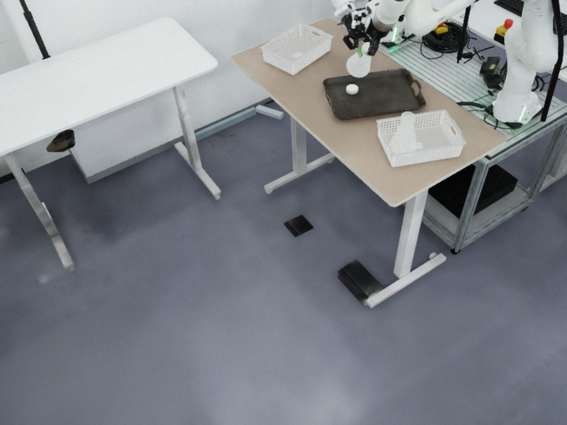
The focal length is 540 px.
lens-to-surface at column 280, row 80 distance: 245 cm
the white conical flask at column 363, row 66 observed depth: 228 cm
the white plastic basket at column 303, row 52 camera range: 259 cm
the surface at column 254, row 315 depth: 268 cm
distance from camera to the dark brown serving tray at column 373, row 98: 232 cm
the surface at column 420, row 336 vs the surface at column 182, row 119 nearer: The surface at column 420, row 336
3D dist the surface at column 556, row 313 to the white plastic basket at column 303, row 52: 176 cm
